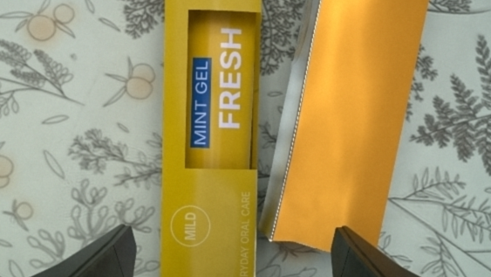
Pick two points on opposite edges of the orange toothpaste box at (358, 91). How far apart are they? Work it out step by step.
Actual span ≈ 4.5 cm
Opposite edges: (289, 77), (407, 102)
Span in pixels = √((407 - 289)² + (102 - 77)²) = 121 px
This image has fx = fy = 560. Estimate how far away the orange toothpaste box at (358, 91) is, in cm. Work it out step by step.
Depth = focal length · actual span / span in pixels = 560 · 4.5 / 121 = 20.8 cm
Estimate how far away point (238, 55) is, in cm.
21.5
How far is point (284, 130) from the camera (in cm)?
20.9
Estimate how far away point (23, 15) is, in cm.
23.5
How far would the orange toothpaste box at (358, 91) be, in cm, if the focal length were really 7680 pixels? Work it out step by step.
Depth = focal length · actual span / span in pixels = 7680 · 4.5 / 121 = 285.6 cm
